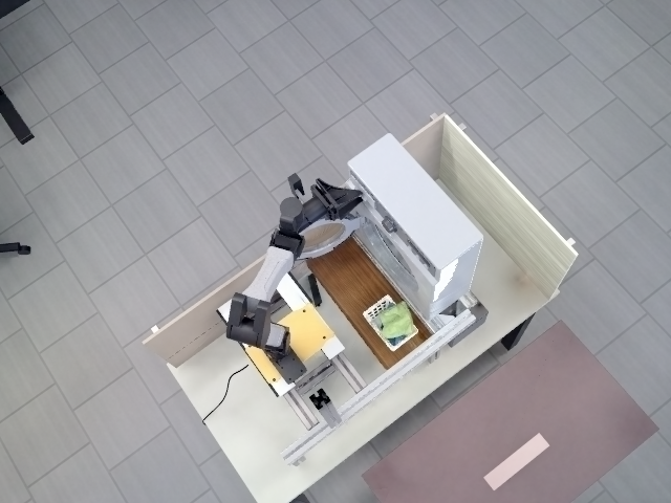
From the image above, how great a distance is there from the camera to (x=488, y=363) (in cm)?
309.3

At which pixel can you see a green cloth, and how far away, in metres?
(403, 324), 2.218 metres

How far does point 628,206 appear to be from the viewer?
3.274m

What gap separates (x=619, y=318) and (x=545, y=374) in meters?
0.942

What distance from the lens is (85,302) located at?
333.8 centimetres

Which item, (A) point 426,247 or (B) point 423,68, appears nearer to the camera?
(A) point 426,247

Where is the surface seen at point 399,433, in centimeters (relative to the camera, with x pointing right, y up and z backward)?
(25.7, -72.4, -302.7)

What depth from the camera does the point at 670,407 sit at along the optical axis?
297.2 cm

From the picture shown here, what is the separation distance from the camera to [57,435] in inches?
123.77

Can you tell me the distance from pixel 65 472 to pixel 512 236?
2.035 meters

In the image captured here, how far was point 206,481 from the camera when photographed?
9.932ft

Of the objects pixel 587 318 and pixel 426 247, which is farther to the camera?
pixel 587 318

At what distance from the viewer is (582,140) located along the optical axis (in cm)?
340.1

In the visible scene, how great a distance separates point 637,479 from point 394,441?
0.930 metres

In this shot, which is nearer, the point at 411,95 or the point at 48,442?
the point at 48,442

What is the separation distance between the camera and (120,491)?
3.042 m

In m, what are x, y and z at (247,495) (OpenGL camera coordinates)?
(-0.345, -0.960, -2.995)

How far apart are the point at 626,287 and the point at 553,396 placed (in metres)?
1.049

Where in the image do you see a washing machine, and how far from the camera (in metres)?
(393, 172), 1.939 metres

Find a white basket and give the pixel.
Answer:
(373, 323)
